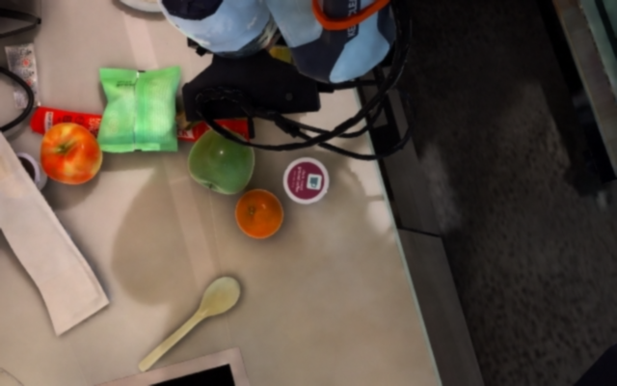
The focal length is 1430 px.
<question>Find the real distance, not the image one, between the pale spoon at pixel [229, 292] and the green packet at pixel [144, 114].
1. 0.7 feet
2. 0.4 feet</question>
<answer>1.</answer>
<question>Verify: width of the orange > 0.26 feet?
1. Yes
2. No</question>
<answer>2.</answer>
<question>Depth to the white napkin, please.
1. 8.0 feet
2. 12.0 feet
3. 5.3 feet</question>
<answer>3.</answer>
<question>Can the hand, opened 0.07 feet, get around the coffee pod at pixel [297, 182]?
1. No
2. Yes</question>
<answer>1.</answer>
